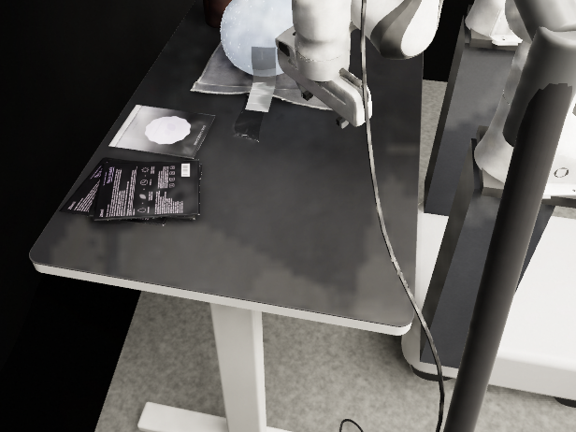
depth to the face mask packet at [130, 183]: 1.0 m.
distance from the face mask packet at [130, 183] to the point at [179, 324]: 0.9 m.
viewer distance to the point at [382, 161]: 1.1 m.
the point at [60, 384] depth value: 1.6 m.
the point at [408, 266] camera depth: 0.9 m.
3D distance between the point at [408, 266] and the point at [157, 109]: 0.6 m.
